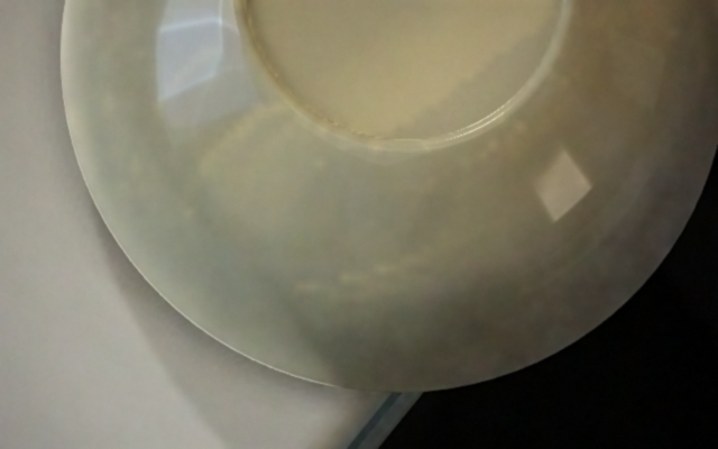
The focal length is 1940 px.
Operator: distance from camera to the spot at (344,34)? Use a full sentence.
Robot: Along the camera's viewing axis, the spot at (344,34) is 353 millimeters out.
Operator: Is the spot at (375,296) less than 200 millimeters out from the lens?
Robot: no
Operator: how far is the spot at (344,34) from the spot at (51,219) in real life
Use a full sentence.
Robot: The vector from the spot at (51,219) to the spot at (344,34) has a length of 97 millimeters.
